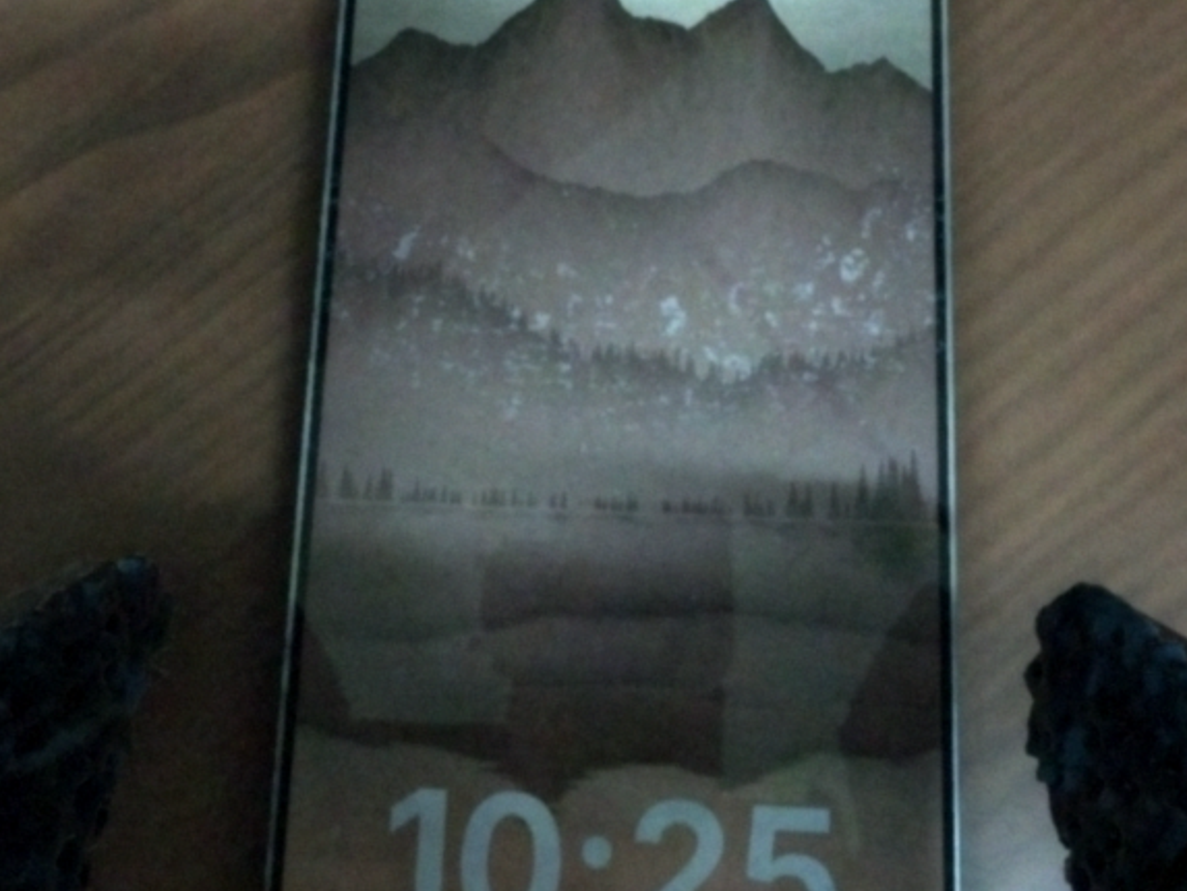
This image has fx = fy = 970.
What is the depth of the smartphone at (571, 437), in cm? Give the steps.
Physical span ≈ 7.8 cm
Edge pixels: (302, 434), (954, 443)
Apparent span = sqrt((954 - 302)^2 + (443 - 434)^2) = 652 px
Distance from the camera = focal length * physical span / apparent span = 970 * 7.8 / 652 = 11.6 cm
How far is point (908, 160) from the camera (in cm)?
12.0
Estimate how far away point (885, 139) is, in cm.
12.1
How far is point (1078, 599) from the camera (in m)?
0.091
